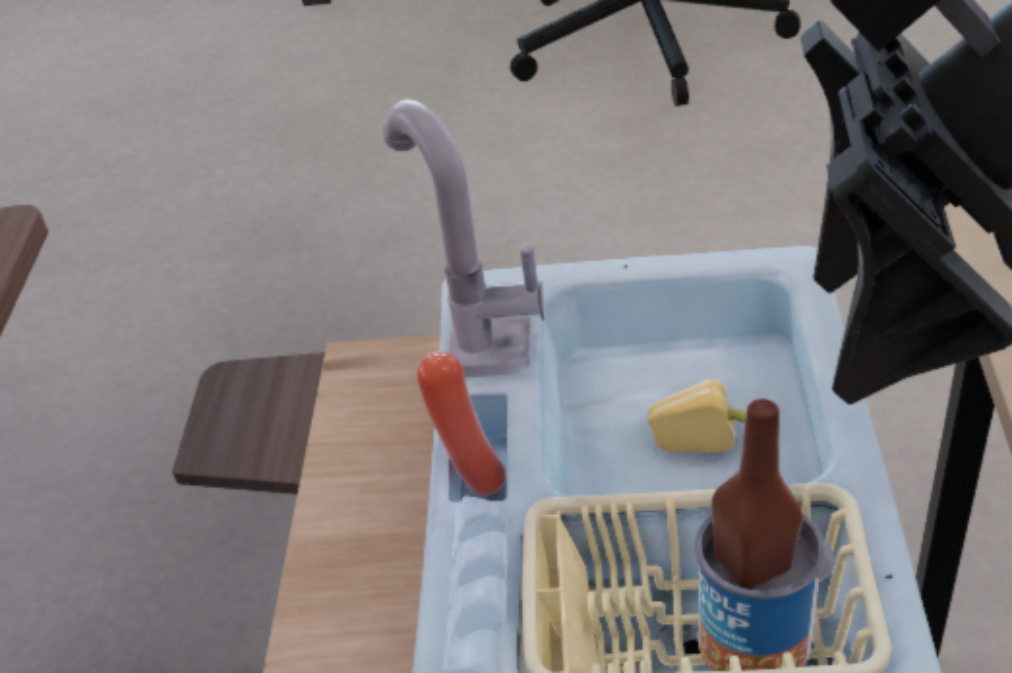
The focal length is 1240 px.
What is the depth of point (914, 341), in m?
0.495
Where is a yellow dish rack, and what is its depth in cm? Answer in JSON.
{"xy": [560, 614], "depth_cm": 67.5}
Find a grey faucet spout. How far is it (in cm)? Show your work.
Position in the image: (463, 250)
Opposite edges: (403, 100), (483, 294)
Size in pixels = √((483 - 403)² + (294 - 100)²) = 210 px
Physical size ≈ 12.6 cm
Depth = focal length × physical size / size in pixels = 1240 × 12.6 / 210 = 74.4 cm
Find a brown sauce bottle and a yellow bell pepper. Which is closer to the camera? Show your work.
Brown sauce bottle: pixel (747, 497), depth ≈ 59.1 cm
Yellow bell pepper: pixel (707, 426), depth ≈ 79.4 cm
Compare the depths: 59.1 < 79.4
Closer: brown sauce bottle
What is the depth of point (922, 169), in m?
0.463
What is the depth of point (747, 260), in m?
0.869
